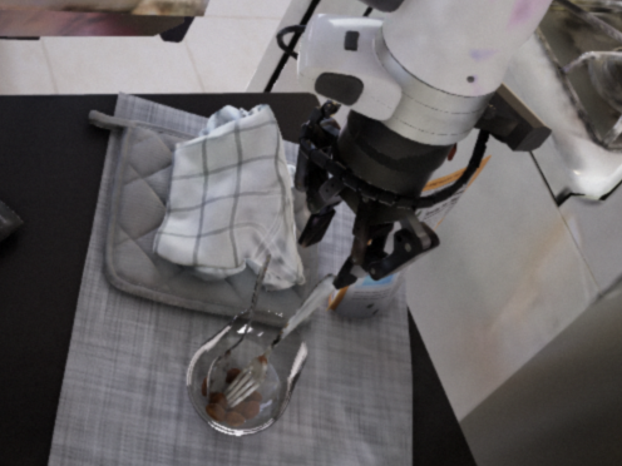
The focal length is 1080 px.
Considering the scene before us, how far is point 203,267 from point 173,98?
240mm

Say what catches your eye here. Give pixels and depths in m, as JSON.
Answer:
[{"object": "white checkered cloth", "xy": [240, 168], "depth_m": 1.026}, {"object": "silver fork", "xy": [325, 284], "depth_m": 0.888}, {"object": "silver spoon", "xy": [261, 276], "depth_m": 0.870}]

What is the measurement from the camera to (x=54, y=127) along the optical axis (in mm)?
1070

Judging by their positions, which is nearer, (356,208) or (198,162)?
(356,208)

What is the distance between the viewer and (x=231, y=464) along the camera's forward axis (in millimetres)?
932

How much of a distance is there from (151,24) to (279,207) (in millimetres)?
416

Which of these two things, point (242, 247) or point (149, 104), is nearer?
point (242, 247)

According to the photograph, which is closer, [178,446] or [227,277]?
[178,446]

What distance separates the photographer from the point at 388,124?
0.709 meters

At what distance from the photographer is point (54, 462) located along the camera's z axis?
34.36 inches

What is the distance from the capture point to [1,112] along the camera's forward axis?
1.055 m

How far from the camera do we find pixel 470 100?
69.1cm

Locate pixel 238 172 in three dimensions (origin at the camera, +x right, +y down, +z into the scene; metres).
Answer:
(-0.069, -0.058, 1.025)

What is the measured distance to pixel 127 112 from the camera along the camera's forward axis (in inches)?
43.88

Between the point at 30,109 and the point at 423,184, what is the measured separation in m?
0.482

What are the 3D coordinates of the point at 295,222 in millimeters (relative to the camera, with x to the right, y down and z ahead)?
(-16, -11, 1109)

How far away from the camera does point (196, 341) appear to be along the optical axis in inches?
39.02

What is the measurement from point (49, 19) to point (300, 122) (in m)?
0.323
